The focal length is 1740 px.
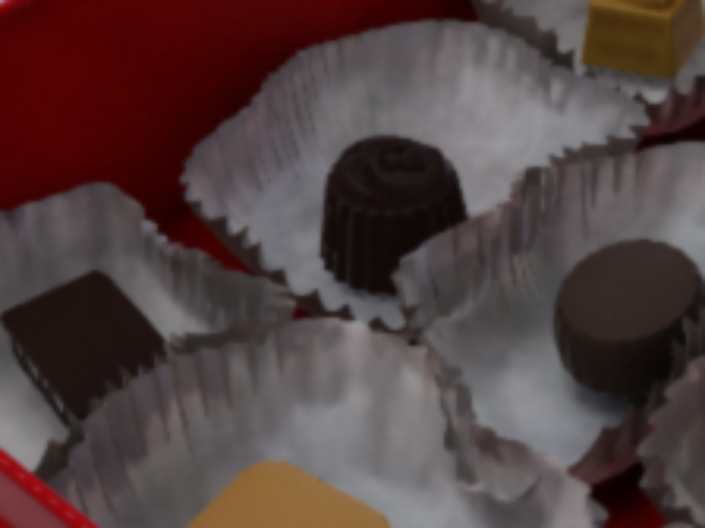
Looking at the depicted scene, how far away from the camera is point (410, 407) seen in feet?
0.934

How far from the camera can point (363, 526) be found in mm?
257

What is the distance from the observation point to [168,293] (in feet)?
1.053

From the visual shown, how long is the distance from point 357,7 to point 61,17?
7.8 centimetres

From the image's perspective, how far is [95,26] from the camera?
0.316 m

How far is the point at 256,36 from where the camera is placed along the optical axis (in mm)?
347

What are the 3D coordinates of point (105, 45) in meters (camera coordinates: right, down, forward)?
(-0.046, -0.040, 0.319)

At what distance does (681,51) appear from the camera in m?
0.373

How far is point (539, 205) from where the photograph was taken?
1.008 feet

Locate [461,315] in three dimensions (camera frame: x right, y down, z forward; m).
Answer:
(0.019, 0.009, 0.303)

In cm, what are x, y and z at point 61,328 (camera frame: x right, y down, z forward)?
(-5.1, 1.1, 30.0)

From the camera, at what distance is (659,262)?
0.296m

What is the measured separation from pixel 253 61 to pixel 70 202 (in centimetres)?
5.0

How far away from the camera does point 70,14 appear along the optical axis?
0.309m
